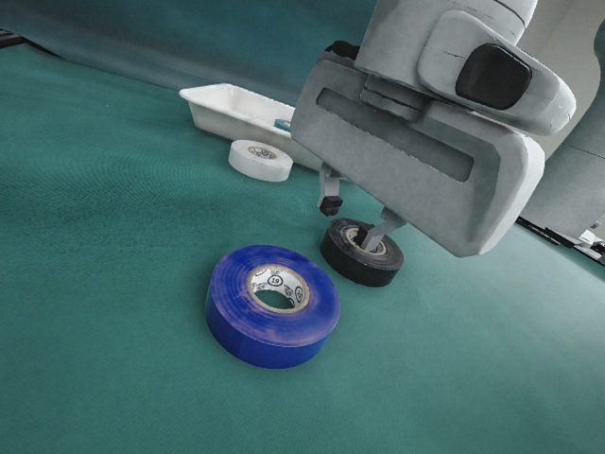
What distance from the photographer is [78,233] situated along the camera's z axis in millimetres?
165

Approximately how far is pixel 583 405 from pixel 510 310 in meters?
0.08

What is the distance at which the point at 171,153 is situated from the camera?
0.29 m

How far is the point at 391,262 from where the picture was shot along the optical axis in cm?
21.9

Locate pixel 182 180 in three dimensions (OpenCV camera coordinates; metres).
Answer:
(-0.113, -0.044, 0.257)

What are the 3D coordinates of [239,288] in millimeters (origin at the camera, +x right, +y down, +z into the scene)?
(-34, 33, 145)

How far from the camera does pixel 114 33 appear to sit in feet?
1.52

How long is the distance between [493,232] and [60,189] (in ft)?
0.92

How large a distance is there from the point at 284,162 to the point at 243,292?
0.721ft

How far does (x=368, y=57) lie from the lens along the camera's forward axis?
167mm

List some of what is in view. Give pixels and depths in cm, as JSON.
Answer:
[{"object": "black tape", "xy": [337, 247], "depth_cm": 21.3}, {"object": "white tape", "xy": [278, 166], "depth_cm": 31.2}, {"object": "blue tape", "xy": [257, 331], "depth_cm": 12.7}]

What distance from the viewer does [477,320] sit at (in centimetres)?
22.8

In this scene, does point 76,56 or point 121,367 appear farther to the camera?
point 76,56

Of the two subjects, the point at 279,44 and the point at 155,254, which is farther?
the point at 279,44

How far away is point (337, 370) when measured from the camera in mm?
147

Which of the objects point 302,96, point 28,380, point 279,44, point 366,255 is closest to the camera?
point 28,380

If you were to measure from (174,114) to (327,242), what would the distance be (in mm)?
329

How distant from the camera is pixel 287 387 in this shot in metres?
0.13
